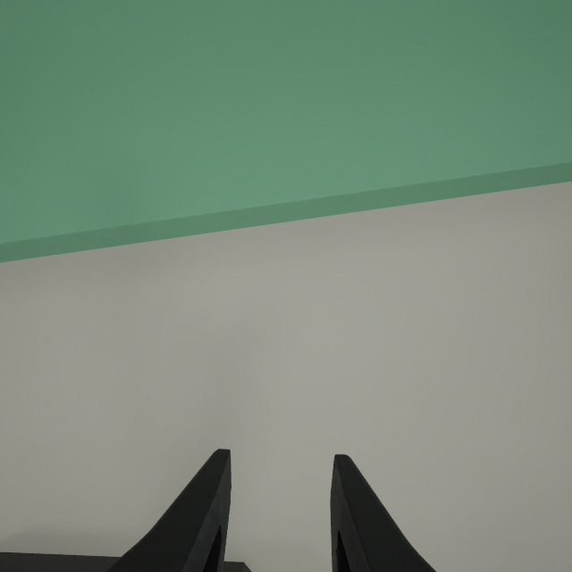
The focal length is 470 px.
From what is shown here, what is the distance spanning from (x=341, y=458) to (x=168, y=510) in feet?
0.126

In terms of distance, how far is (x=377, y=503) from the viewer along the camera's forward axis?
81 millimetres

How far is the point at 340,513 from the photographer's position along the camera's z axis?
8.8 cm

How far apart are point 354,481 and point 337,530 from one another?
0.012 m

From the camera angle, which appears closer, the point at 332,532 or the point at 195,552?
the point at 195,552

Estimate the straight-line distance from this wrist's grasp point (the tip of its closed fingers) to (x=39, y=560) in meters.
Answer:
0.939

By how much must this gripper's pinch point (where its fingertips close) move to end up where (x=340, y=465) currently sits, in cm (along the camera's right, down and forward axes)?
(1.2, -0.5, -1.0)

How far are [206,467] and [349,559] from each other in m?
0.031

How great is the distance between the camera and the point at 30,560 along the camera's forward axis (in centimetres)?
81.7

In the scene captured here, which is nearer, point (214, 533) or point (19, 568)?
point (214, 533)

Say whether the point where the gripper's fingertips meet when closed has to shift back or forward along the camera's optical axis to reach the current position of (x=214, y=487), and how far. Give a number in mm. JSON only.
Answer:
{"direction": "back", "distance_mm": 21}

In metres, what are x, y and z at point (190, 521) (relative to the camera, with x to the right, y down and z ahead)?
(-0.015, 0.036, 0.073)

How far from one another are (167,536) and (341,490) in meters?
0.033

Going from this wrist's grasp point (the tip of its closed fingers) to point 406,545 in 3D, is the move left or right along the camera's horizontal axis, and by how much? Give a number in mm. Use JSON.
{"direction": "right", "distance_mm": 19}

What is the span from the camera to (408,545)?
6.9cm

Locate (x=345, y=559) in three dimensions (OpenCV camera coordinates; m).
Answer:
(0.011, 0.052, 0.090)

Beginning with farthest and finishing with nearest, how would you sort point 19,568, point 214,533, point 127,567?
point 19,568 > point 214,533 > point 127,567

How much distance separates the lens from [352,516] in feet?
0.252

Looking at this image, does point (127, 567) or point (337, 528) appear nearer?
point (127, 567)

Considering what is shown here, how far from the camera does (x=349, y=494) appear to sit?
8.3 centimetres

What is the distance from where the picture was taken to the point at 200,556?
73mm

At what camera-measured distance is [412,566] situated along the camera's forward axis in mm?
64

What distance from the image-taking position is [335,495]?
9.7cm

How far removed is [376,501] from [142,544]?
3.9 cm

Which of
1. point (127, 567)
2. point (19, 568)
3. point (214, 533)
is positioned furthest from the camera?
point (19, 568)

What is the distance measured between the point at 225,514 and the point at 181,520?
0.090 feet

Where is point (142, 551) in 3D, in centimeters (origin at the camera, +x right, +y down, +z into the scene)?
(-2.0, 3.7, 6.5)
